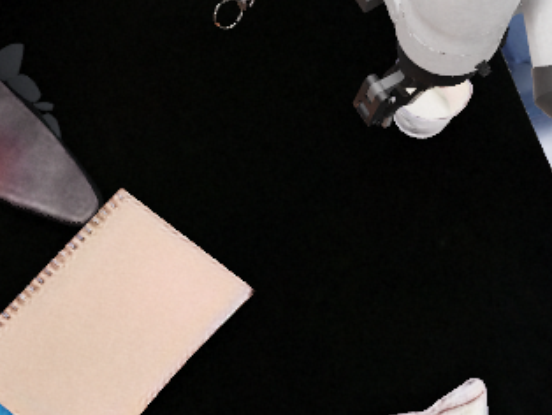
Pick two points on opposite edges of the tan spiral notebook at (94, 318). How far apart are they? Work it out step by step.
Real span ≈ 14.5 cm
Opposite edges: (42, 272), (165, 383)
Span in the image = √((165 − 42)² + (383 − 272)²) = 166 px
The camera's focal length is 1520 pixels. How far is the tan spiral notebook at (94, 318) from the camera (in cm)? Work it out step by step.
Depth = focal length × real span ÷ span in the image = 1520 × 14.5 ÷ 166 = 132.8 cm
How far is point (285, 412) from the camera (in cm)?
133.5
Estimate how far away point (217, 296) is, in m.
1.349
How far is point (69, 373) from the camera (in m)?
1.292
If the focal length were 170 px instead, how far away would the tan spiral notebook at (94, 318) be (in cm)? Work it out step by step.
Depth = focal length × real span ÷ span in the image = 170 × 14.5 ÷ 166 = 14.8 cm
